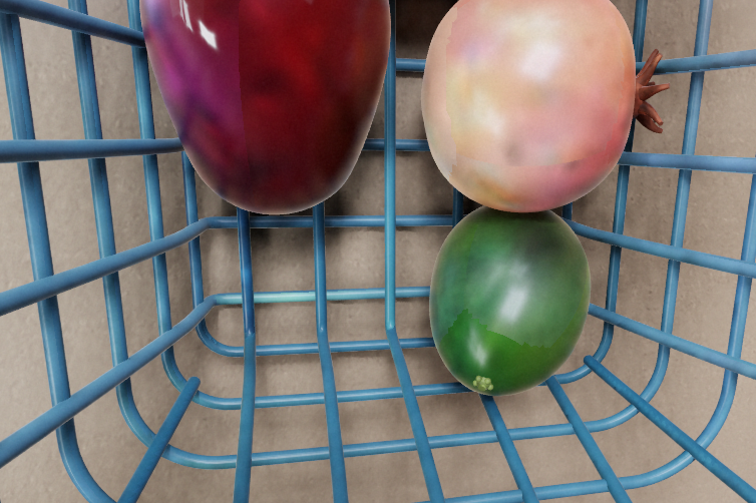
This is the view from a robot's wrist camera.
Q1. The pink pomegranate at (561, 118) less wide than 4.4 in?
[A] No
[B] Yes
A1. [B] Yes

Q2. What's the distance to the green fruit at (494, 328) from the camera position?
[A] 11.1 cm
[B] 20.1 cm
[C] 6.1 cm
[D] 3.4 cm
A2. [B] 20.1 cm

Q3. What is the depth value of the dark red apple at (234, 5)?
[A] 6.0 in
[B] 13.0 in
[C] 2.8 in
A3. [A] 6.0 in

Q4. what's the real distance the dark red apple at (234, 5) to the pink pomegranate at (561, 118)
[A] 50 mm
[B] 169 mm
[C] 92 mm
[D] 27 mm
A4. [C] 92 mm

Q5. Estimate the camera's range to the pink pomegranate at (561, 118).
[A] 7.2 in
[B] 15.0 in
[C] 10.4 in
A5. [A] 7.2 in

